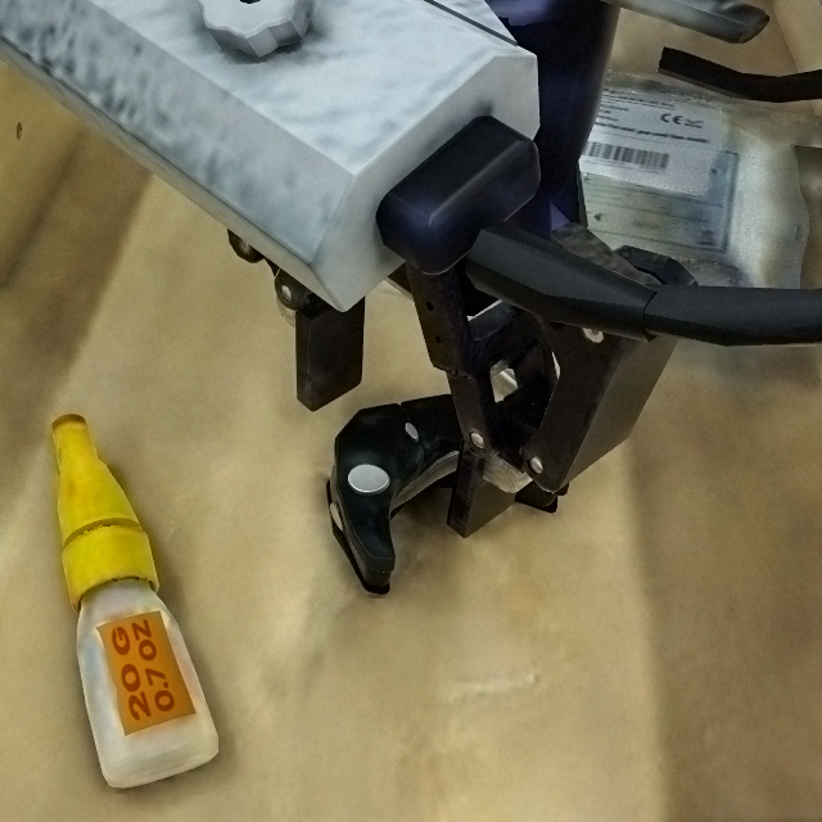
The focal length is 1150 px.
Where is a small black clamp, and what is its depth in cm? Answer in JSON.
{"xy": [388, 461], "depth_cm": 33.1}
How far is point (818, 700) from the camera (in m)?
0.307
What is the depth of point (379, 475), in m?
0.327
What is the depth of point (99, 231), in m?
0.443
